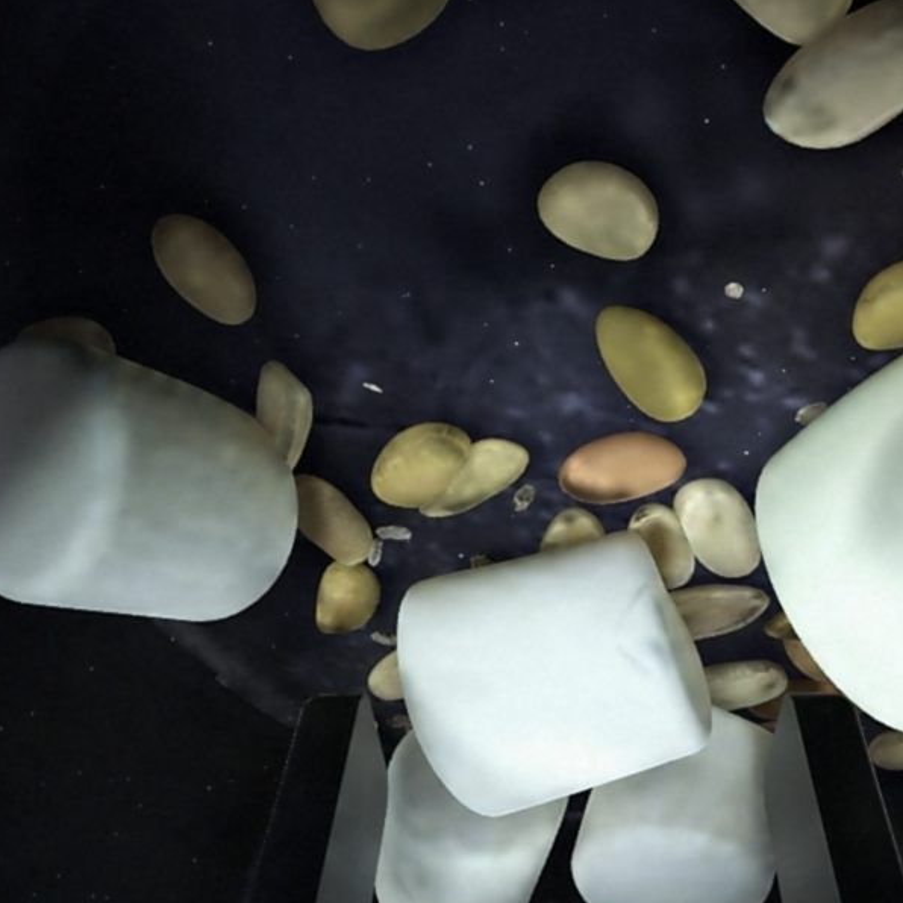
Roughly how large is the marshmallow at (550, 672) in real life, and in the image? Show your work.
True size ≈ 3.4 cm
Edge pixels: (407, 713), (689, 633)
Apparent size = √((689 - 407)² + (713 - 633)²) = 293 px
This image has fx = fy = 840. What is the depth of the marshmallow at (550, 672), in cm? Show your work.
Distance from the camera = focal length × true size / apparent size = 840 × 3.4 / 293 = 9.7 cm
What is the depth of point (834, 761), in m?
0.09
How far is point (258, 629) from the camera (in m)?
0.13
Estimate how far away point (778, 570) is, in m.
0.08
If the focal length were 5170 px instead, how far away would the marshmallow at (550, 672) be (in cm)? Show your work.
Distance from the camera = focal length × true size / apparent size = 5170 × 3.4 / 293 = 60.0 cm
